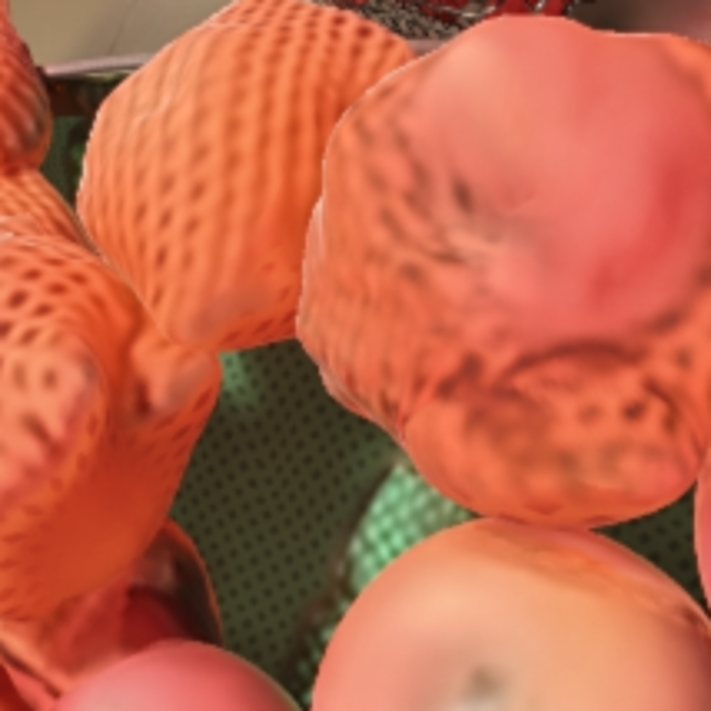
(1) What's the distance from my viewpoint to pixel <177, 659>?
Solution: I'd estimate 18.4 centimetres.
(2) How distant is the half netted pink apple seen at <583, 237> from pixel <177, 659>?
Solution: About 12.6 centimetres.
(3) which one closer to camera, pixel <68, 676> or the half netted pink apple seen at <583, 237>?
Solution: The half netted pink apple seen at <583, 237>.
(4) What's the z-distance of pixel <377, 157> from the camera?
Solution: Approximately 15.5 centimetres.
(5) Let me know the depth of pixel <543, 181>.
Solution: Looks like 15.5 centimetres.
(6) depth of pixel <473, 559>
Solution: Somewhere near 15.4 centimetres.
(7) What's the distance to pixel <513, 446> from the camera position?
Solution: It's 13.6 centimetres away.
